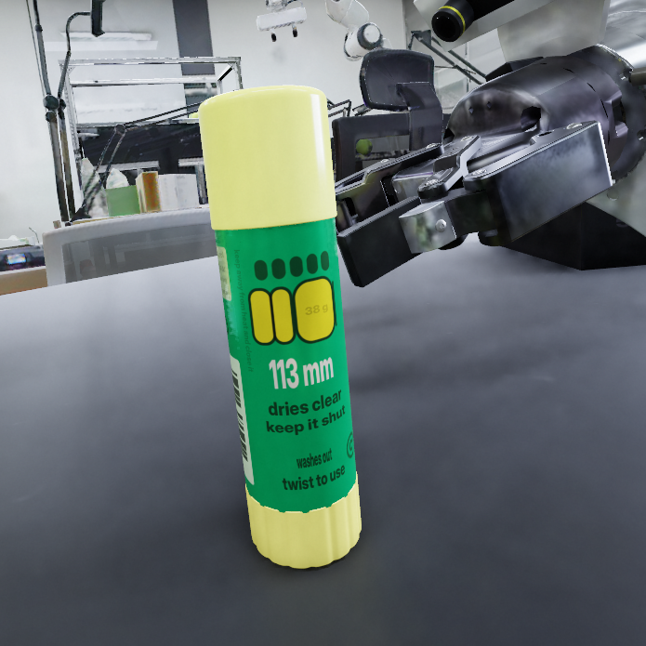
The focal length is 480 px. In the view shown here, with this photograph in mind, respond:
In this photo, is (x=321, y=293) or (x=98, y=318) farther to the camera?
(x=98, y=318)

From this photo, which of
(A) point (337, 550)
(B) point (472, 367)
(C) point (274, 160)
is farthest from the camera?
(B) point (472, 367)

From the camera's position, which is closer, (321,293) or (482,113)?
(321,293)

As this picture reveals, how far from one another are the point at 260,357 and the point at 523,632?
0.08 metres

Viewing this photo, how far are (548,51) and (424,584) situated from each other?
0.26 meters

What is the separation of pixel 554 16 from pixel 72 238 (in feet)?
3.04

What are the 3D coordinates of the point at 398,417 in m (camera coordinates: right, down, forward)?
(0.028, 0.036, 0.196)

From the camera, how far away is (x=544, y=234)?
469 millimetres

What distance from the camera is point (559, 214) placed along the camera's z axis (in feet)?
0.60

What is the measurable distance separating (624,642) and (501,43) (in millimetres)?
279

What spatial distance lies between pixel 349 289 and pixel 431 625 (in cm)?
32.4

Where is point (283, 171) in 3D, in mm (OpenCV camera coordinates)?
(-8, -32, 98)

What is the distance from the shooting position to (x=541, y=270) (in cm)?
43.0

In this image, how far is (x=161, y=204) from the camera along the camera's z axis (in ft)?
4.97

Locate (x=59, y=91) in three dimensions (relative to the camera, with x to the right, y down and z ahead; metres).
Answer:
(-0.978, -0.860, 1.596)

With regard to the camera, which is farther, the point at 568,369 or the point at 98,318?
the point at 98,318

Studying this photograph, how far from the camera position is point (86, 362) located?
0.937 feet

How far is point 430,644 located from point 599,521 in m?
0.06

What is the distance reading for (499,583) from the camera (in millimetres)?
120

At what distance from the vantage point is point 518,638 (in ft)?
0.35

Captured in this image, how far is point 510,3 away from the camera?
0.785ft

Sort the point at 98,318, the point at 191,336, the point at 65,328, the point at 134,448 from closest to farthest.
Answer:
the point at 134,448
the point at 191,336
the point at 65,328
the point at 98,318

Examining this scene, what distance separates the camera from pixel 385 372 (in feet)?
0.79
